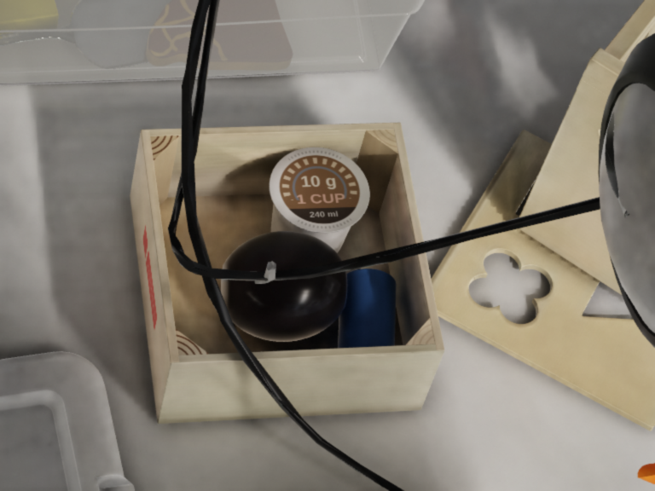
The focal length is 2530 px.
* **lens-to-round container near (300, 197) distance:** 1.25 metres
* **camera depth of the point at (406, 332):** 1.26 metres
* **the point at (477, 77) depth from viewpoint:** 1.37 metres
